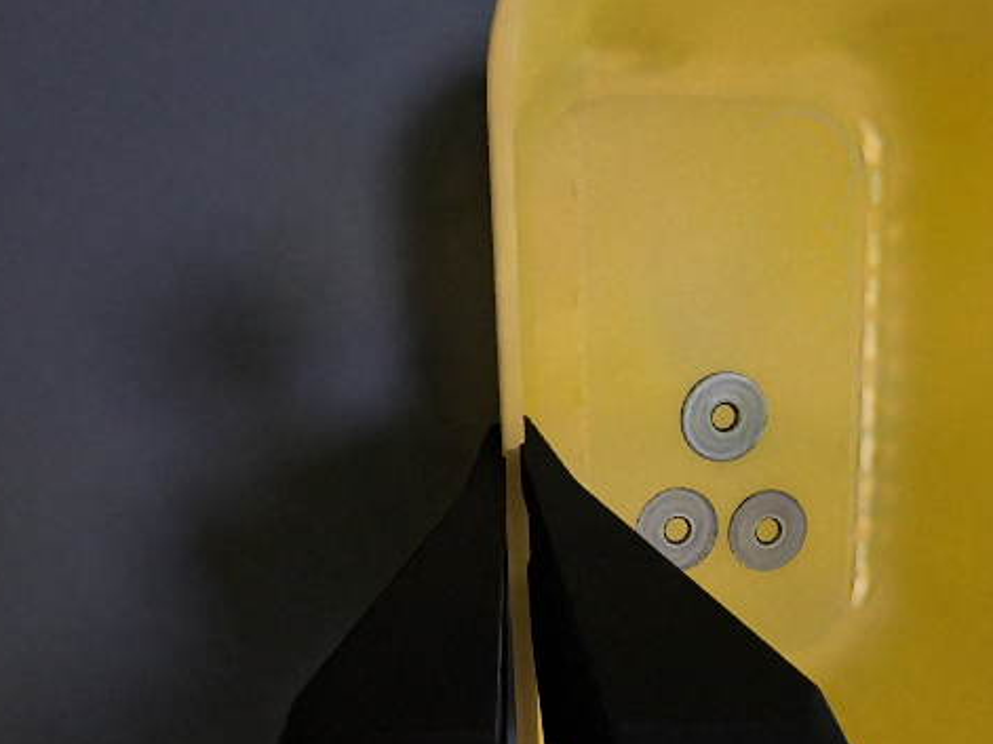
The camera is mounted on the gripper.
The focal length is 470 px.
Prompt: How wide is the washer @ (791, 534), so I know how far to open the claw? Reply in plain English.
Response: Width-wise, the washer @ (791, 534) comes in at 30 millimeters.

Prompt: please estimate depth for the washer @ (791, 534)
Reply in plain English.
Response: The camera is separated from the washer @ (791, 534) by 173 millimeters.

